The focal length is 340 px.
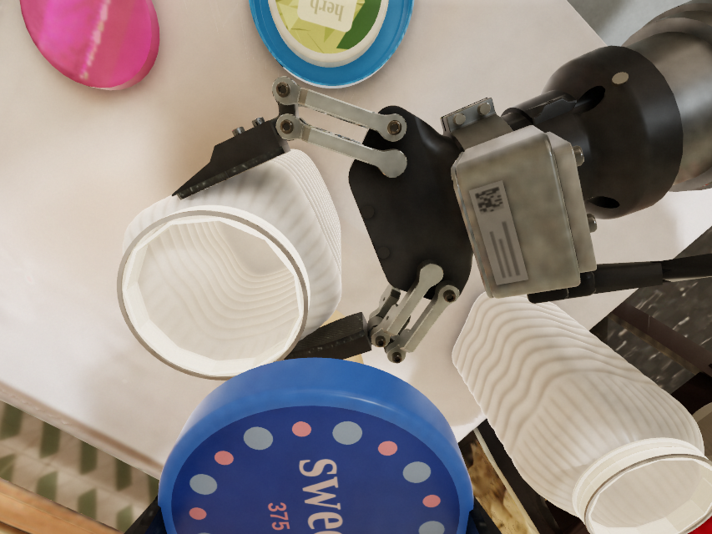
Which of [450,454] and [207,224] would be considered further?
[207,224]

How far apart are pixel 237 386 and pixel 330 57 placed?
0.913ft

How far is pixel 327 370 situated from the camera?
8.5 cm

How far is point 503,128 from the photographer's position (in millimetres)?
131

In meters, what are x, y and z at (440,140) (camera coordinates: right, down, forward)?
(0.034, -0.052, 0.140)

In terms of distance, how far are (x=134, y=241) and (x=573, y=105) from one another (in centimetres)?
18.2

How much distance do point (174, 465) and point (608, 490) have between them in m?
0.352

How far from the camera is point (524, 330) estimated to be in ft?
0.998

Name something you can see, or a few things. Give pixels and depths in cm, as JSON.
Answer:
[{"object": "white ribbed jar", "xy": [594, 448], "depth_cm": 22.2}]

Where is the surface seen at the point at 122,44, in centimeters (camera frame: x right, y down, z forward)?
(-19.1, -18.2, 26.4)

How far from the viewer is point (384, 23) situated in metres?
0.286

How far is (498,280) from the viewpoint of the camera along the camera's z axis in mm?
96

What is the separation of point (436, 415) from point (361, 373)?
24 millimetres

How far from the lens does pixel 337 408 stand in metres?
0.080

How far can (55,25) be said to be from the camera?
255 millimetres

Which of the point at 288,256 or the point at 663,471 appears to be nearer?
the point at 288,256

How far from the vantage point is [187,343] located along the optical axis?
19.8cm

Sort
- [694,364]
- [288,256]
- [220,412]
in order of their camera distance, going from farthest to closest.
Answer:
[694,364], [288,256], [220,412]
